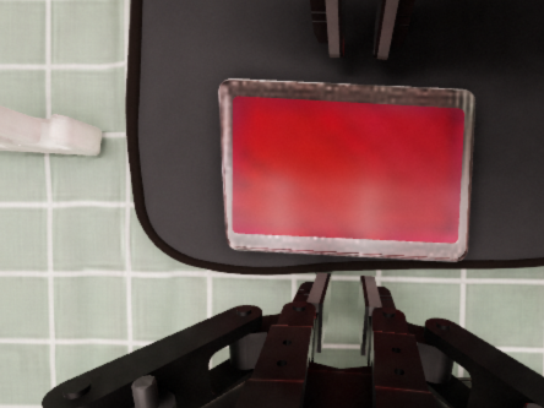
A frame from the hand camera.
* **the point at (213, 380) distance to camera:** 10.3 cm.
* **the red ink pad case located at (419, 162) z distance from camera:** 15.3 cm.
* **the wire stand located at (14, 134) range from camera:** 19.4 cm.
